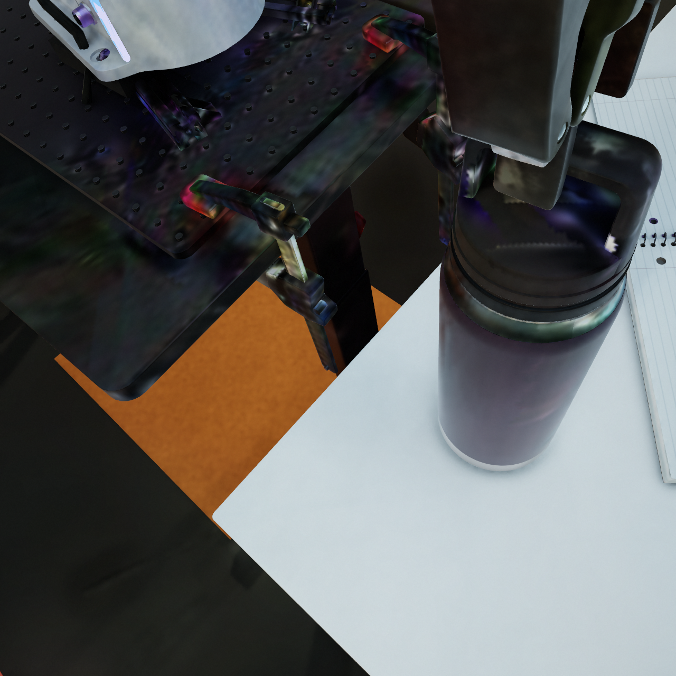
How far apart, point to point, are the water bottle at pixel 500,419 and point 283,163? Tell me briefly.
About 10.2 inches, straight-line.
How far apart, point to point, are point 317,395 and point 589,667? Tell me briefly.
About 36.9 inches, straight-line.
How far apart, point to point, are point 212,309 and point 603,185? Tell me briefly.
About 11.0 inches, straight-line.
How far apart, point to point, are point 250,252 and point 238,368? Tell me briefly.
About 36.6 inches, straight-line.
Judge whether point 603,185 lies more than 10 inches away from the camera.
no
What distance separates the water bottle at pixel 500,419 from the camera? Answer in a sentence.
Its depth is about 13.4 inches.
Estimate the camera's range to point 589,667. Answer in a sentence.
Its depth is about 14.5 inches.
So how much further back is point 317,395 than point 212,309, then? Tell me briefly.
Roughly 34.0 inches.
